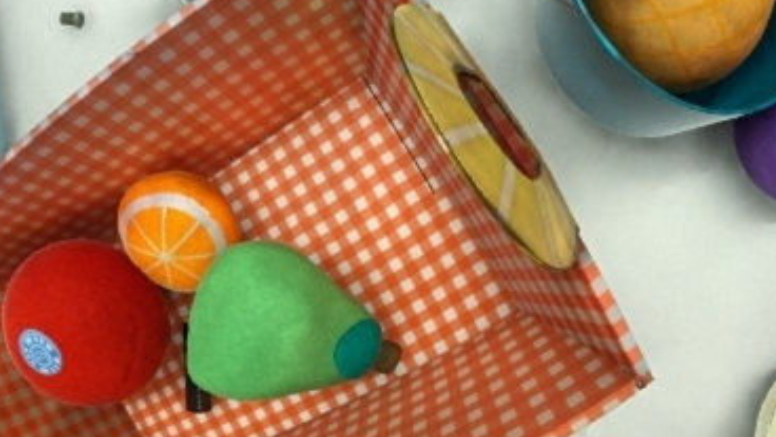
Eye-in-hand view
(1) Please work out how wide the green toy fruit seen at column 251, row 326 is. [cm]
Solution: 7.2 centimeters
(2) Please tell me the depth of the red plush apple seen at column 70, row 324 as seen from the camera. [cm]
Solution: 19.3 centimeters
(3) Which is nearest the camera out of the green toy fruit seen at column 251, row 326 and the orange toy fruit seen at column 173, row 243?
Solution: the green toy fruit
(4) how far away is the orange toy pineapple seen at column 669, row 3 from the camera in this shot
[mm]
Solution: 147 millimeters
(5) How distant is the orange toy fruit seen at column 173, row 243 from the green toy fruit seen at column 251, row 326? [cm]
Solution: 5.3 centimeters
